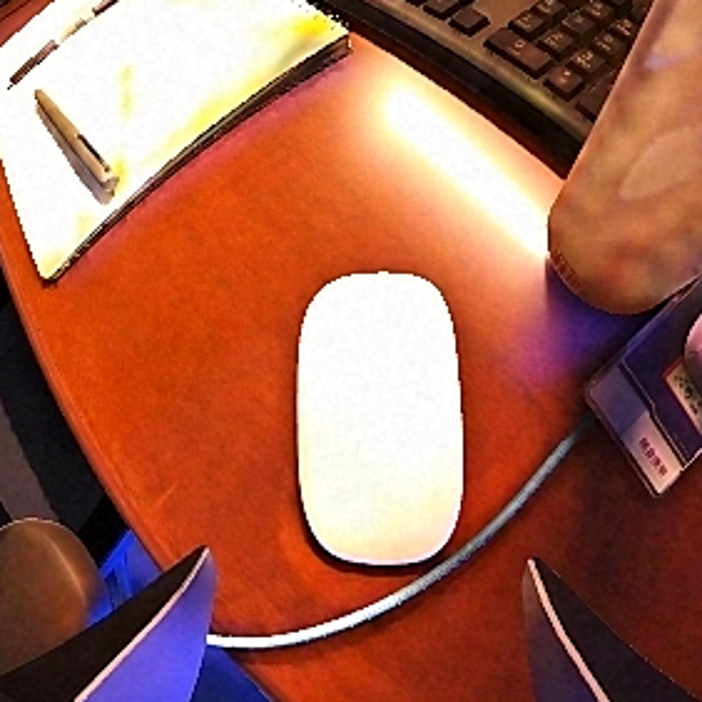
Of the white computer mouse located at x=362, y=511 and the pen located at x=93, y=160, the one with the larger depth is the pen.
In camera coordinates, the spot at x=411, y=38 has a depth of 21.2 cm.
From the lens, the id badge located at x=660, y=451 is about 15.7 cm away.
As far as I can tell, the white notebook located at x=118, y=70 is 24.1 cm from the camera.
The photo places the thermos bottle located at x=690, y=125 at a depth of 7.5 cm.
Taking depth into account, the pen located at x=93, y=160 and the thermos bottle located at x=690, y=125 are 25.6 cm apart.
